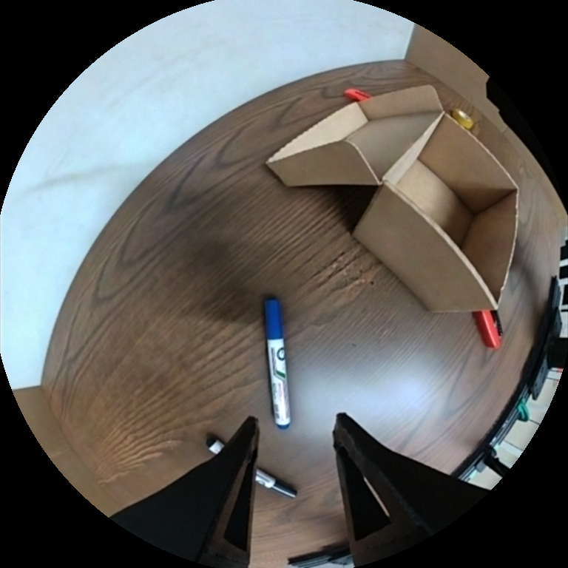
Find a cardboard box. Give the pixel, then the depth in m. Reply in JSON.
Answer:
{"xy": [461, 239], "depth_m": 0.197}

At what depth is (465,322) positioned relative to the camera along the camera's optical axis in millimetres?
185

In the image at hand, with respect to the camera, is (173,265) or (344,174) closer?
(344,174)

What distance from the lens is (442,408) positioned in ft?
0.56

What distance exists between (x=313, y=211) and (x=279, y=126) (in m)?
0.17

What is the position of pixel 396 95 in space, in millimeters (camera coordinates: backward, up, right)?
(-154, 254, 152)

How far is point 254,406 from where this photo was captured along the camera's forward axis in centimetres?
19.3

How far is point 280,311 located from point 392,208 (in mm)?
142

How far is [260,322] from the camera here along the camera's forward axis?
205 millimetres

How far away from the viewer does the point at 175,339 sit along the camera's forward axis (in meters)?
0.21

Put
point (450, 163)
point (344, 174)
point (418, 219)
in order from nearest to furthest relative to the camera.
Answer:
point (418, 219), point (344, 174), point (450, 163)

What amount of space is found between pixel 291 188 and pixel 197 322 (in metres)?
0.19

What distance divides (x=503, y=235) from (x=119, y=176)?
512 mm

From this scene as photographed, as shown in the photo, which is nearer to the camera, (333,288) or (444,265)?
(444,265)

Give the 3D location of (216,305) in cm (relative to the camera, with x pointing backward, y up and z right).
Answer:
(-21.1, -2.3, -7.4)

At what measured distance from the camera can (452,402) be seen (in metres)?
0.17

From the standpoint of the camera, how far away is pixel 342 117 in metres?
0.21

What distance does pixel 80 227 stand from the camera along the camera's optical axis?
200 millimetres
